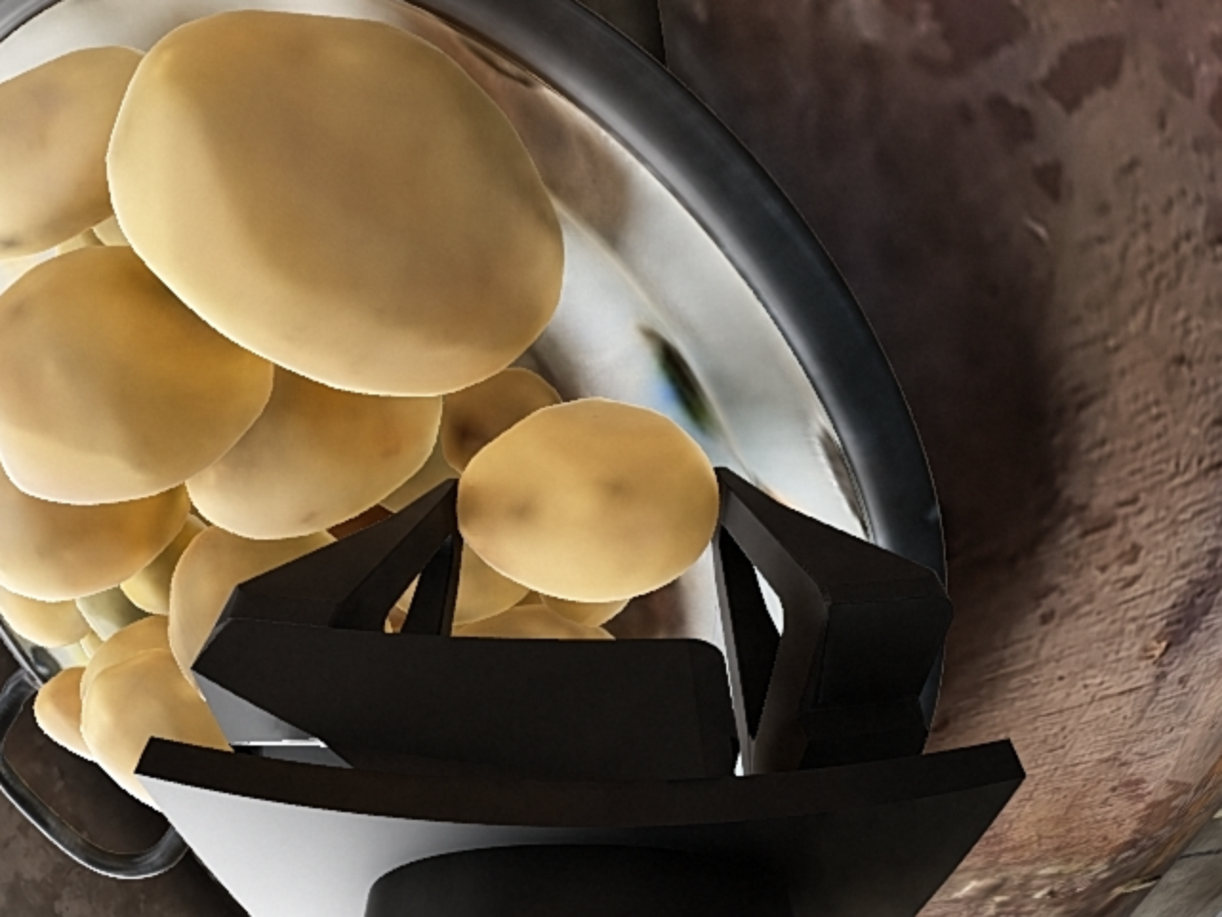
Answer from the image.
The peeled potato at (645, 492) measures 5.6 cm across.
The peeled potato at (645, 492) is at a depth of 14.0 cm.
